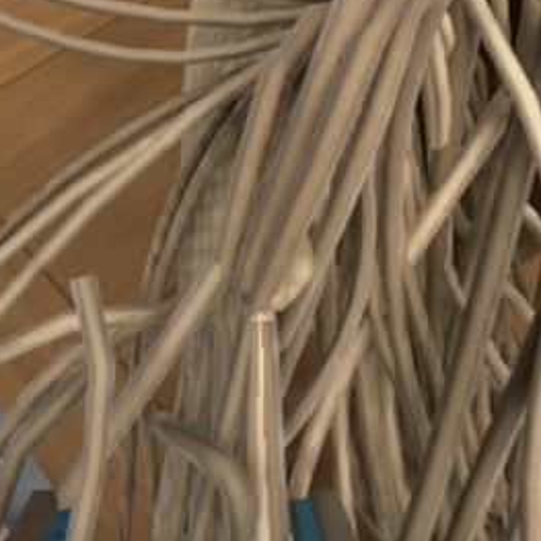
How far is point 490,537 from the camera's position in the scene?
163 millimetres

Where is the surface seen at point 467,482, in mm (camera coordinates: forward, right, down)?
(100, 34, 35)

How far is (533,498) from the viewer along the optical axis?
0.087 metres

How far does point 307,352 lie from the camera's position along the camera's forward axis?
0.298m

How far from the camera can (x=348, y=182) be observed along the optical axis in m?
0.065

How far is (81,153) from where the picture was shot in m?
0.326

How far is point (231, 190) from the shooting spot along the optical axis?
70 mm

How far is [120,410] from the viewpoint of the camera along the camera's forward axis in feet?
0.285

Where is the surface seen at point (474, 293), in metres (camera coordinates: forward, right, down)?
(0.089, 0.034, 0.001)

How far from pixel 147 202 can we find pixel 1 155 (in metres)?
0.119

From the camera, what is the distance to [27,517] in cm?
8.8

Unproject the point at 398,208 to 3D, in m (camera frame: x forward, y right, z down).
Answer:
(0.092, 0.023, -0.014)

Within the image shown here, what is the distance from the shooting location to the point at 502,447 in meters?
0.097
